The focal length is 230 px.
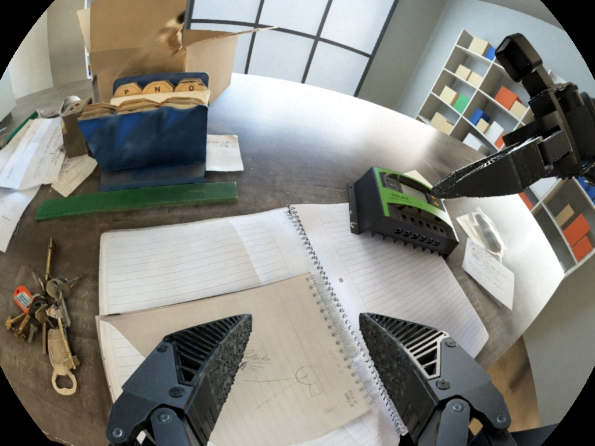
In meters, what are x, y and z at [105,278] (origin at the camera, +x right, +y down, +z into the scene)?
(-0.181, 0.052, 0.156)

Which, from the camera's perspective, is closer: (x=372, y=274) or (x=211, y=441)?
(x=211, y=441)

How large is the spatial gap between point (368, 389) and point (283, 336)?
0.095 metres

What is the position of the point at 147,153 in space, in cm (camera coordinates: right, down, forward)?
(-18.7, -8.8, 23.3)

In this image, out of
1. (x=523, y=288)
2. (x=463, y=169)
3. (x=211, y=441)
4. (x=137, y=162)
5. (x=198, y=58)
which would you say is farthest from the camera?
(x=523, y=288)

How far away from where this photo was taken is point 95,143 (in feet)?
0.599

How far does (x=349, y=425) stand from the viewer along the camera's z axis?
0.448 ft

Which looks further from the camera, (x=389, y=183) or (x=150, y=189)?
(x=389, y=183)

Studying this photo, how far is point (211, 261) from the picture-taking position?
0.684ft

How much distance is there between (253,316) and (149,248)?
0.412 feet

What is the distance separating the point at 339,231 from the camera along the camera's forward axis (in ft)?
0.936

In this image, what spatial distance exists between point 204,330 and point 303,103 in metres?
0.594

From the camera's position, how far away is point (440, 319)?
240 millimetres

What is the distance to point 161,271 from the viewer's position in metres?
0.186

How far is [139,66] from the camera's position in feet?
0.782

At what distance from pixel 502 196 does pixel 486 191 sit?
36.62 inches

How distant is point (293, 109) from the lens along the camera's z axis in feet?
1.664
